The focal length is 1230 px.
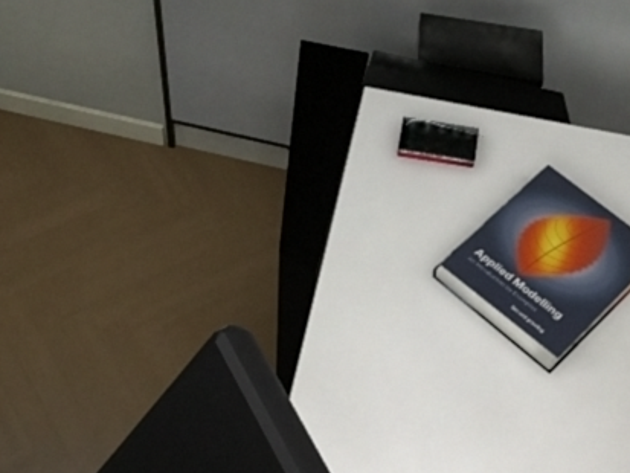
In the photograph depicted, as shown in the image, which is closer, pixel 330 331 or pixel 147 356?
pixel 330 331

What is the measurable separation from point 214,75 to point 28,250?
1.748 feet

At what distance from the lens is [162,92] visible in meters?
2.577

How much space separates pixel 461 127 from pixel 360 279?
11.55 inches

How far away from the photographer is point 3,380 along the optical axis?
94.06 inches

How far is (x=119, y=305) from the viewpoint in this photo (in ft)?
8.166

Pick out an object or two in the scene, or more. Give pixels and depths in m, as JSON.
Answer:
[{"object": "dark blue thick book", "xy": [572, 249], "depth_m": 1.671}]

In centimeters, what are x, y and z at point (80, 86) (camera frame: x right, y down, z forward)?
(-50.3, -32.3, 263.2)

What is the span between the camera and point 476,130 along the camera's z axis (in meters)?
1.802

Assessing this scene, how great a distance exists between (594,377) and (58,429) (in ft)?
3.705

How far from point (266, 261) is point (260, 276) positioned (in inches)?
1.54

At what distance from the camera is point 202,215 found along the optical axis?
2617 mm

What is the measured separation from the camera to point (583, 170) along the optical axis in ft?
5.903

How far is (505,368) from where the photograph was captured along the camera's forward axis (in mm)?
1620

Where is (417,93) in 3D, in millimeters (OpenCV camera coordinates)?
(159, -221, 1892)

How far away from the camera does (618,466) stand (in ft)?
5.087
